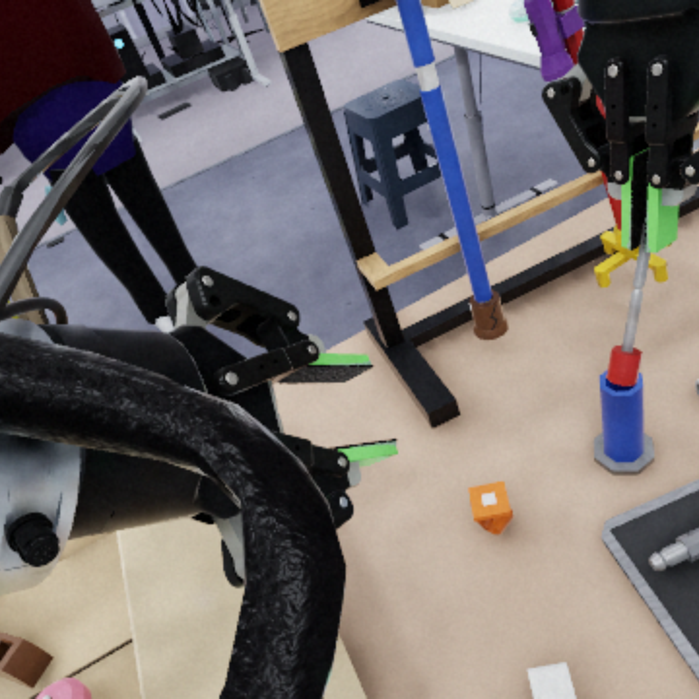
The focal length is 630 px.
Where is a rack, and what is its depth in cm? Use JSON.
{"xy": [437, 406], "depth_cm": 57.9}
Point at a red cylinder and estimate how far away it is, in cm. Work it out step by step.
Pixel: (626, 375)
Edges: (620, 384), (646, 252)
Size in pixels = sqrt((646 - 620)^2 + (384 - 252)^2) = 135 px
Actual size ≈ 8.4 cm
Distance from the camera = focal length * actual size / size in pixels = 630 * 8.4 / 135 = 39.2 cm
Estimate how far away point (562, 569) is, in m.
0.459
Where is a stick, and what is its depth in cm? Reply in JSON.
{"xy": [445, 138], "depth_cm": 50.0}
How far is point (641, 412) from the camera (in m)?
0.473
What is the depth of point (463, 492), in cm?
53.1
